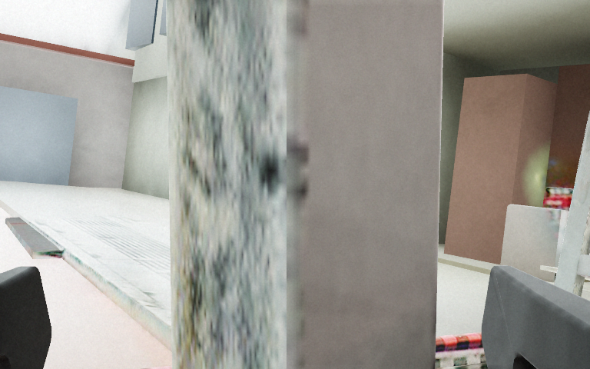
What distance separates the surface at 262,218 from the camera?
77 millimetres
I want to know how far the surface at 492,295 is from the camera.
100 millimetres
Guess how far the surface at 206,347 is from the lens.
89 millimetres
The surface at 362,267 is how far from the surface at 340,284?
4 millimetres
Judge whether the surface at 34,280 lies more than 210 millimetres away from the camera. (yes/no)
no
How far off is the surface at 340,284 from whoever took this picture?
80 millimetres
How far off is the surface at 362,267 from whoever took this picture?
82 millimetres
camera to the surface at 399,311 distance pls
88 millimetres
